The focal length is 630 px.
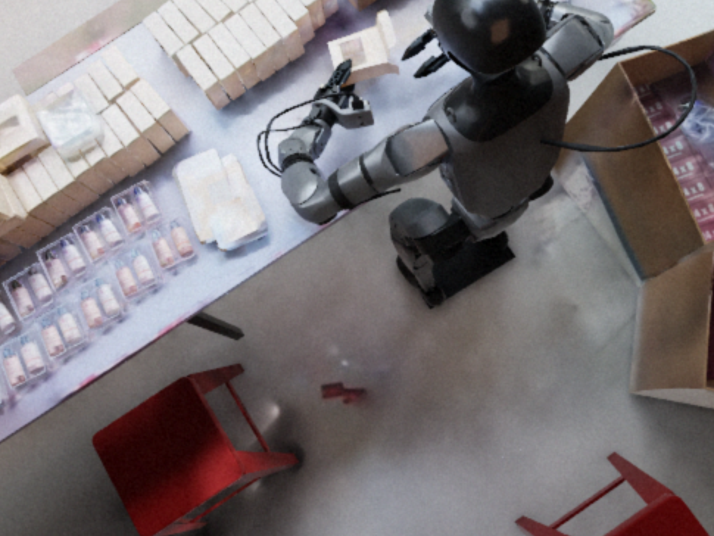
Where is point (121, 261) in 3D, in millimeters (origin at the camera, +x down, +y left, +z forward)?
(-13, 465, 1237)

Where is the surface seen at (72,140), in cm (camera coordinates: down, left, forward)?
(-23.9, 53.3, 117.4)

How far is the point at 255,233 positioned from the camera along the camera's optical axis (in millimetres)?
1222

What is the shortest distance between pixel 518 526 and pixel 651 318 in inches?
27.11

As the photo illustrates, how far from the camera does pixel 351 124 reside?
3.882 feet

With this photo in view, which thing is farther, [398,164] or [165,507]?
[165,507]

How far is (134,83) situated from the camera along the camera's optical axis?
123.3cm

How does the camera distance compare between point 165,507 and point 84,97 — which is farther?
point 165,507

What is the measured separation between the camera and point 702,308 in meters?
1.408

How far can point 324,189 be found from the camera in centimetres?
99.7

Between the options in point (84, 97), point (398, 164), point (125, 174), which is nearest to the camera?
point (398, 164)

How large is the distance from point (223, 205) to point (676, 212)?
108.3cm

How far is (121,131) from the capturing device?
47.41 inches

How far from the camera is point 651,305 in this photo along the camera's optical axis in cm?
176.9

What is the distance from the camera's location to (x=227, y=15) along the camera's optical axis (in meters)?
1.256

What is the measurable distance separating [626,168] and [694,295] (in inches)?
15.56

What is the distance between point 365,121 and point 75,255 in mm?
628
